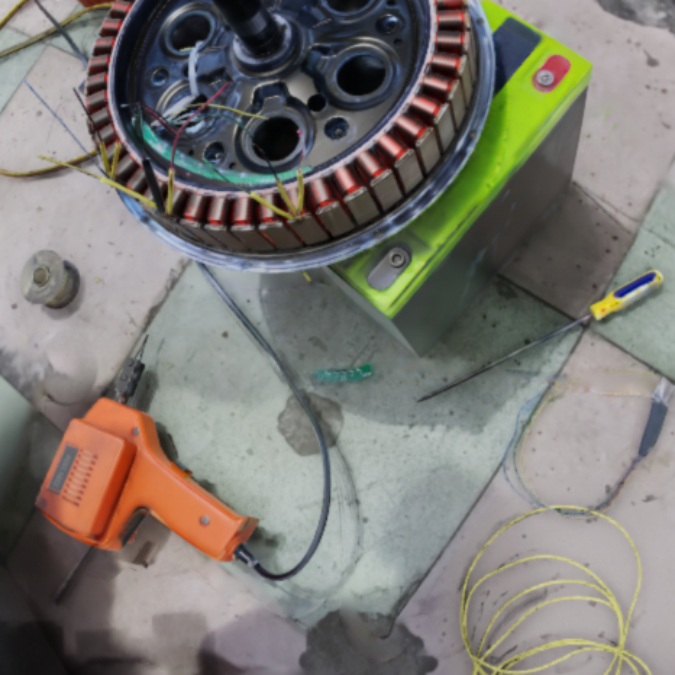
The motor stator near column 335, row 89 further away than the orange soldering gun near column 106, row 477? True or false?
false
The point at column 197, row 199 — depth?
about 32.2cm
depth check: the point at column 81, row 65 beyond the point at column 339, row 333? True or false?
true
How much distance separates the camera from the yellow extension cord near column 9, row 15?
about 68.3cm
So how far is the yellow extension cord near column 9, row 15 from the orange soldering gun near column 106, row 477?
about 54.6cm
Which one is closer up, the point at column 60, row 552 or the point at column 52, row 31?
the point at column 60, row 552
